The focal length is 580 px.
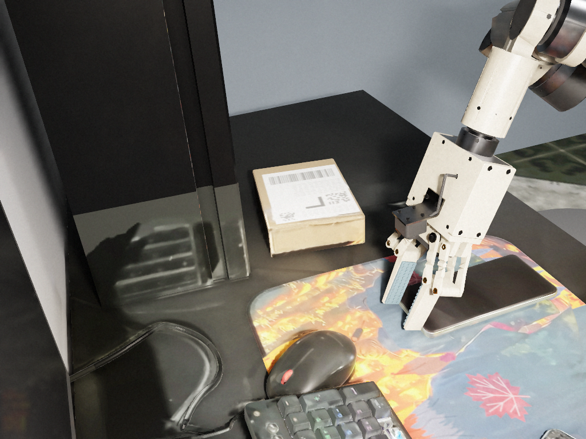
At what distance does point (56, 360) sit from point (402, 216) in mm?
330

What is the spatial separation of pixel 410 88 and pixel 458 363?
1.845 meters

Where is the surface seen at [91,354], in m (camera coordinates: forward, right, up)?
(0.630, -0.218, -0.145)

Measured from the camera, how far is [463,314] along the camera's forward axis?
62.6cm

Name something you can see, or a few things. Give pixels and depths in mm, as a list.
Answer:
- computer case (178,196): 643 mm
- cardboard box (323,206): 773 mm
- black cable (193,406): 553 mm

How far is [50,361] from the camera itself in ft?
1.284

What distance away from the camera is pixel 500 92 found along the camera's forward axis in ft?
1.694

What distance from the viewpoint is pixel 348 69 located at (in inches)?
84.67

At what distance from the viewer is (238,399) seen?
56.3 centimetres

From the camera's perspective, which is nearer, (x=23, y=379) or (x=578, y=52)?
(x=23, y=379)

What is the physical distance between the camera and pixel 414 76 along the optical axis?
7.407 feet

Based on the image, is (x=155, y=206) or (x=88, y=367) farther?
(x=155, y=206)

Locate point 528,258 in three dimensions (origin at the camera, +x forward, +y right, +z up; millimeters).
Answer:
(714, 288, -47)

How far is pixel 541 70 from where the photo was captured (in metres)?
0.721

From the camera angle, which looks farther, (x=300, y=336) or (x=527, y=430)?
(x=300, y=336)

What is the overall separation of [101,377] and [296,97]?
1665 millimetres

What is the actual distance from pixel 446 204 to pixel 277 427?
255mm

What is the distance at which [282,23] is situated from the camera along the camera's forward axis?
1985mm
